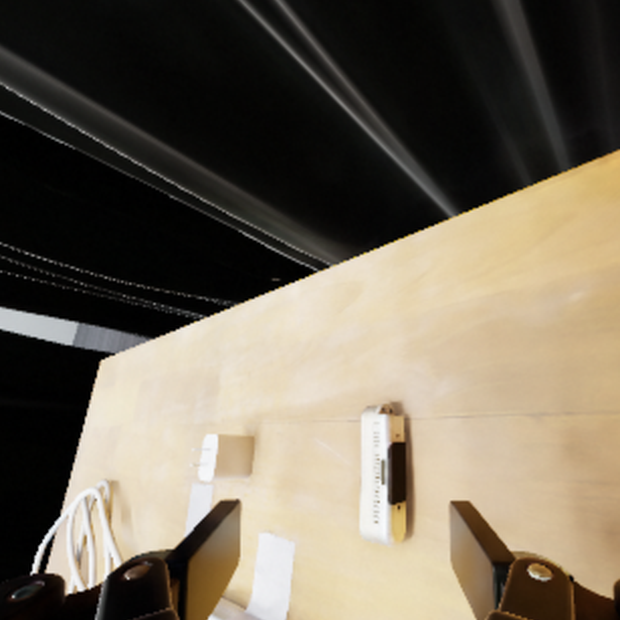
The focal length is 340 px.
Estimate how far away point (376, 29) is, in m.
0.200
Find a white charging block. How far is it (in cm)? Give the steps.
Position in the image: (235, 449)
Endpoints: (201, 457), (253, 457)
Apparent span = 253 − 201 = 52 px
Real span ≈ 4.8 cm
Depth = focal length × real span / apparent span = 340 × 4.8 / 52 = 31.4 cm
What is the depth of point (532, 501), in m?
0.184
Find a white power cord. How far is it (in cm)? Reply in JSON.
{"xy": [110, 538], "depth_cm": 45.2}
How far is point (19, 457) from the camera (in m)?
0.683
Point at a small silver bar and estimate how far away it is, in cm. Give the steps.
Position in the image: (386, 455)
Endpoints: (362, 475), (405, 475)
Apparent span = 405 − 362 = 43 px
Real span ≈ 2.9 cm
Depth = focal length × real span / apparent span = 340 × 2.9 / 43 = 22.9 cm
